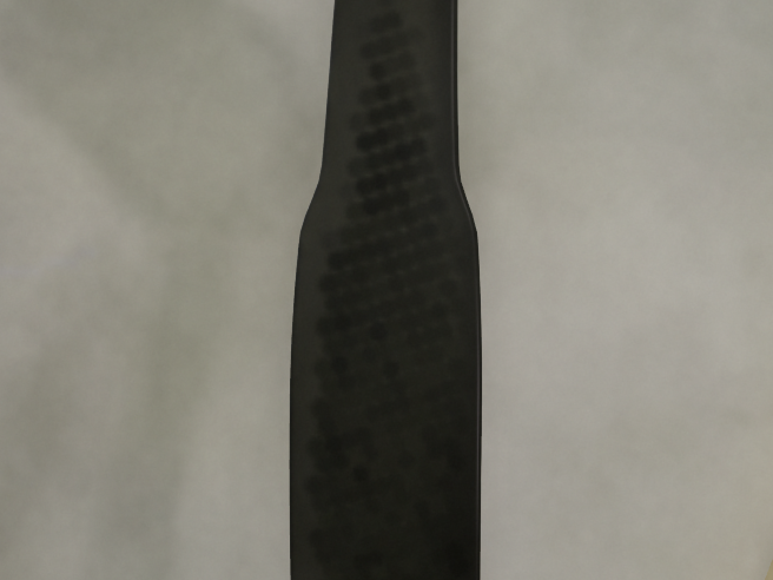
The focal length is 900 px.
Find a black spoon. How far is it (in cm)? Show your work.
Position in the image: (417, 251)
Edges: (289, 410), (481, 410)
Apparent size = 481 - 289 = 192 px
Real size ~ 2.5 cm
Depth = focal length * real size / apparent size = 900 * 2.5 / 192 = 11.7 cm
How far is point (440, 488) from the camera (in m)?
0.117
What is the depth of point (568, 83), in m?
0.207
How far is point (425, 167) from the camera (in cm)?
12.0
